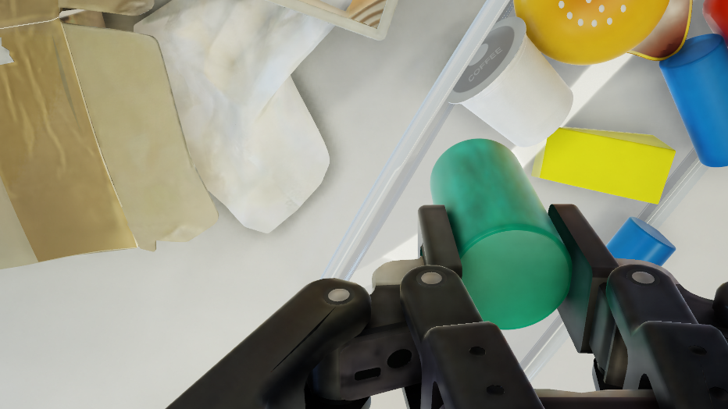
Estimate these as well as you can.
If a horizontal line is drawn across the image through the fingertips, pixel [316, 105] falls above it.
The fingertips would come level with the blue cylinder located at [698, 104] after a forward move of 6 inches.
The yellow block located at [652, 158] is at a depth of 13 inches.
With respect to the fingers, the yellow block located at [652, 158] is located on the right.
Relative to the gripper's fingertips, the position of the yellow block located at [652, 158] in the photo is higher.
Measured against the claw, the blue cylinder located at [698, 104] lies right.
